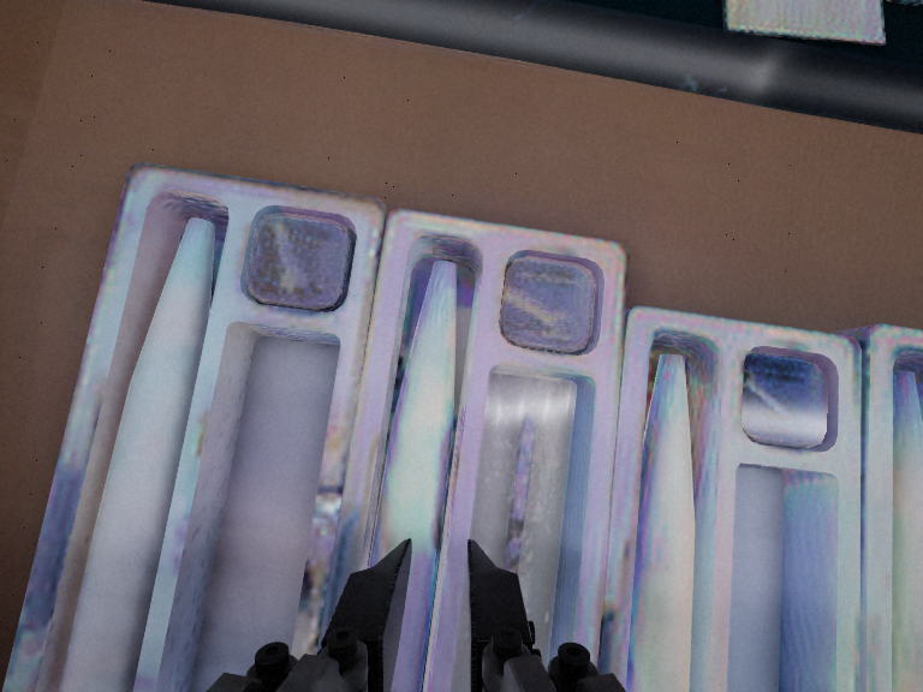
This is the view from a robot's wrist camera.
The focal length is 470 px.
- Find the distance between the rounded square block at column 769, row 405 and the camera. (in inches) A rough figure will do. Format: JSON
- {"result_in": 8}
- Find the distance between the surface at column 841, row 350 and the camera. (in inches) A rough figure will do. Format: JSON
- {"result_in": 8}
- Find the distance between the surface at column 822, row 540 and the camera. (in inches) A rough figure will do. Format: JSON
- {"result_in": 8}
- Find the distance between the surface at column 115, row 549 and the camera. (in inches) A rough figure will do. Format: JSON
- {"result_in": 7}
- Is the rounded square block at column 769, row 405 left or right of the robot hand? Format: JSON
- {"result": "right"}
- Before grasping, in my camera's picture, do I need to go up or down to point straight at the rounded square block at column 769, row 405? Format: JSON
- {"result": "up"}
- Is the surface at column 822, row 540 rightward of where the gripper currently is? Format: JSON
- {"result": true}
